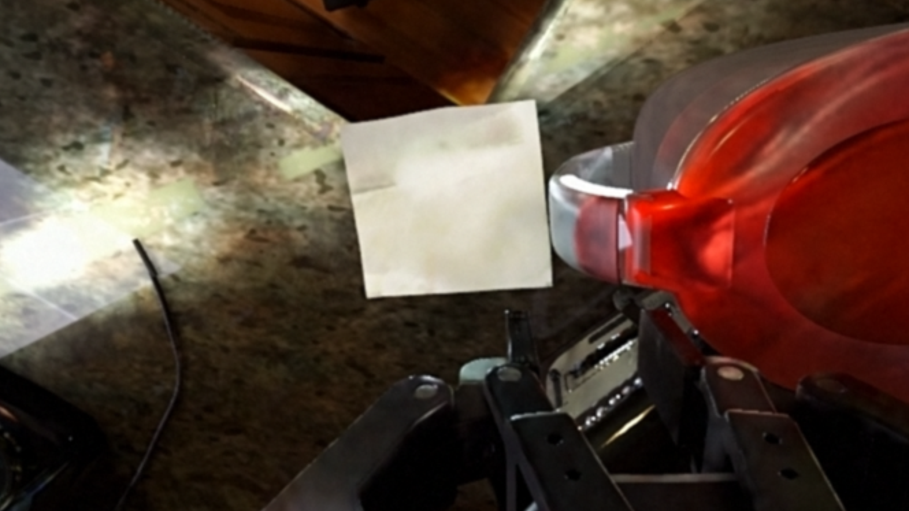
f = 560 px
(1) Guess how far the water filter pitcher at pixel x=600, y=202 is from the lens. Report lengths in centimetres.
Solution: Seen from the camera, the water filter pitcher at pixel x=600, y=202 lies at a depth of 20.9 centimetres.
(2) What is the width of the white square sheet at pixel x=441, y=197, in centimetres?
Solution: Width-wise, the white square sheet at pixel x=441, y=197 comes in at 16.0 centimetres.
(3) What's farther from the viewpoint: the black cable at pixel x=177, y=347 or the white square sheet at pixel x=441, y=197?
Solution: Of the two, the black cable at pixel x=177, y=347 and the white square sheet at pixel x=441, y=197, the farther is the black cable.
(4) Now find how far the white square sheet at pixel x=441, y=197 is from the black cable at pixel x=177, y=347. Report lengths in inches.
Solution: The real-world distance between the black cable at pixel x=177, y=347 and the white square sheet at pixel x=441, y=197 is approximately 11.8 inches.
